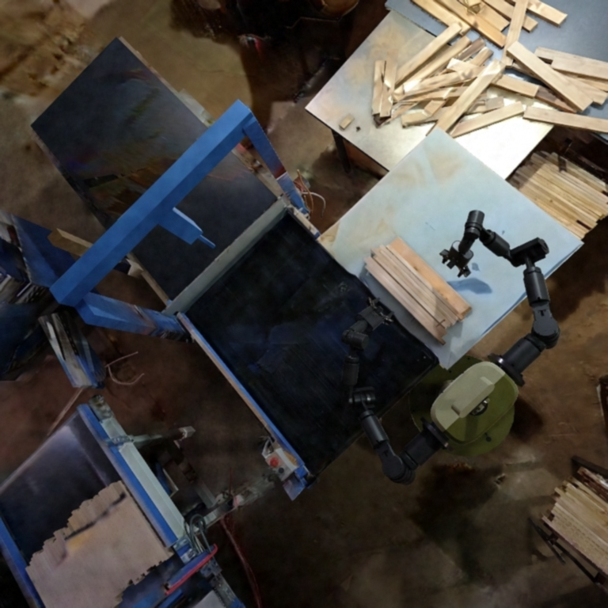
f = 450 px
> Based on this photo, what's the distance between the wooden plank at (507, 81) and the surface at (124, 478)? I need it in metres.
About 2.98 metres.
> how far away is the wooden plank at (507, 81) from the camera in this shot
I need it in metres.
About 2.45 metres.
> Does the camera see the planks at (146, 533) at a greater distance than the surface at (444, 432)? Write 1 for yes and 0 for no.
1
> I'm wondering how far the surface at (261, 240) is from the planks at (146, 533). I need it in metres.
About 1.63 metres.
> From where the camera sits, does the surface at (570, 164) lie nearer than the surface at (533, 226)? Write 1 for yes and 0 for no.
0
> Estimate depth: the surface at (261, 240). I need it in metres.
About 2.45 metres.
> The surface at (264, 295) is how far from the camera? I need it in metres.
About 2.39 metres.
